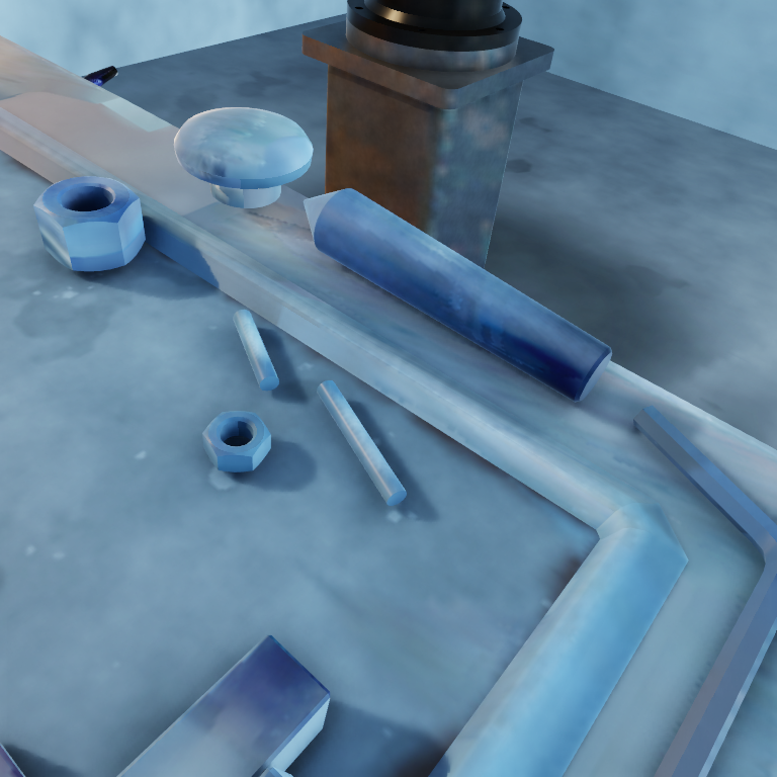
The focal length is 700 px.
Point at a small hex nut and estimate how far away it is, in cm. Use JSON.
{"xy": [230, 423], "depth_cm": 15.7}
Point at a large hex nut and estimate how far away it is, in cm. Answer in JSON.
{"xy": [112, 218], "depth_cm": 18.8}
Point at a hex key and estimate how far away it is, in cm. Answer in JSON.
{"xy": [731, 688], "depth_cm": 12.7}
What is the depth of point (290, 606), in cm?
13.5
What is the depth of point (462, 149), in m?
0.55
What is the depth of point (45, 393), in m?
0.17
